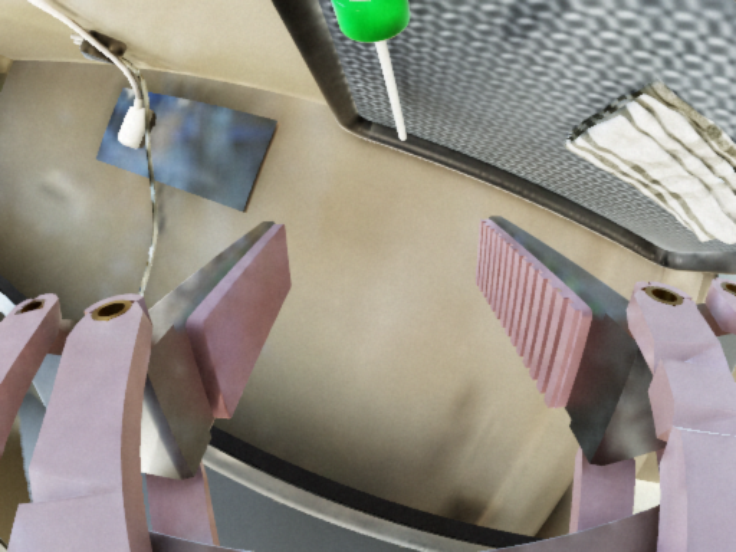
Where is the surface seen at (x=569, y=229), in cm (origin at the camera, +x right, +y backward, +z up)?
(19.1, -31.6, 4.4)

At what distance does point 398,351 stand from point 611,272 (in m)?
0.224

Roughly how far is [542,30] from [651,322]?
0.134m

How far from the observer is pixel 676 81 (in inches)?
3.74

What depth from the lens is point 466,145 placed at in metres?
0.287

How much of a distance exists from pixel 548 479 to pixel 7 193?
0.851 m

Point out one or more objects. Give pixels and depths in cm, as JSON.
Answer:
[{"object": "striped cloth", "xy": [666, 131], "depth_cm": 11.9}, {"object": "white power cord", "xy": [49, 10], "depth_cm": 17.0}, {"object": "socket plate", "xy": [204, 154], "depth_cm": 33.9}]

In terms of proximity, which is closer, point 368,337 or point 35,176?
point 368,337

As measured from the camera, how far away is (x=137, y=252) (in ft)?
1.192

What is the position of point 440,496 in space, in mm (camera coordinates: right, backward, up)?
(77, -343, -233)

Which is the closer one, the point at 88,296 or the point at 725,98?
the point at 725,98

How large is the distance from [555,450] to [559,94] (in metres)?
0.340

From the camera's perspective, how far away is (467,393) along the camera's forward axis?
334 millimetres

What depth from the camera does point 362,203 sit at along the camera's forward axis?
33.5 centimetres

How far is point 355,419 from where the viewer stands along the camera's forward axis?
34.7 cm

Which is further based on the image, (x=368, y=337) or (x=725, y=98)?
(x=368, y=337)

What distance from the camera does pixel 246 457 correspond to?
9.75 inches

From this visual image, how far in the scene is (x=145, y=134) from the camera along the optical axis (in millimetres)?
314
